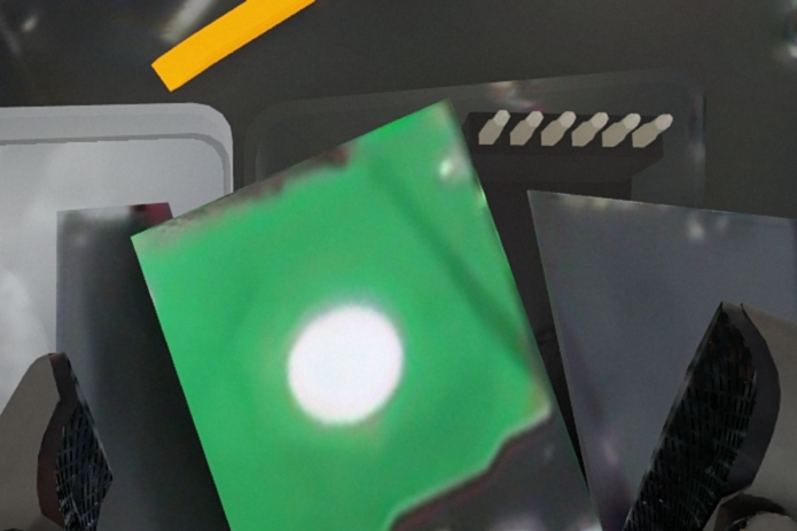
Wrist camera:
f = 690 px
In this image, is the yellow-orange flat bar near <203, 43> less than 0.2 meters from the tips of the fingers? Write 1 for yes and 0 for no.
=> 1
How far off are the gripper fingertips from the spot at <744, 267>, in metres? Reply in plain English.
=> 0.087 meters from the fingertips.
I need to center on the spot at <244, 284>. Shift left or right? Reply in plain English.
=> left
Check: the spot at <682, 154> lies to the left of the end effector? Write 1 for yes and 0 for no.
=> 0
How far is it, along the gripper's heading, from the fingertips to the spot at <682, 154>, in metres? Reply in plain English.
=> Roughly 0.062 meters.
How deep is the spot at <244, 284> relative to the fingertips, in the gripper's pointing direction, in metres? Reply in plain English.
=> 0.008 meters or so.
